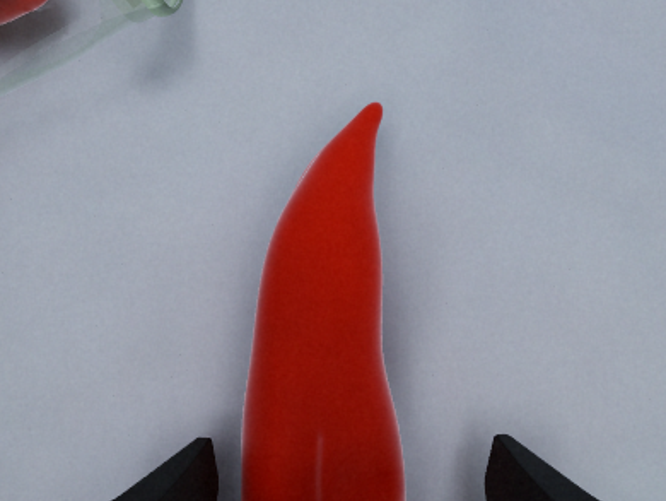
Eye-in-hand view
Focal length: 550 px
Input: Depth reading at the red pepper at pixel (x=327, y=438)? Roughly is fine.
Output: about 9 centimeters
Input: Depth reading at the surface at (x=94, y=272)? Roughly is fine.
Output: about 15 centimeters
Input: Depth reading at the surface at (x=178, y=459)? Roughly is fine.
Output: about 9 centimeters
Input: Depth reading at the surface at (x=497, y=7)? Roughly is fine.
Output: about 19 centimeters
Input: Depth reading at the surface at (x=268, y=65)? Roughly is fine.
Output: about 18 centimeters
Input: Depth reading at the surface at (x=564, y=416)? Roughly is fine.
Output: about 13 centimeters
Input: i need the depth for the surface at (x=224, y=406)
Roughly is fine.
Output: about 14 centimeters
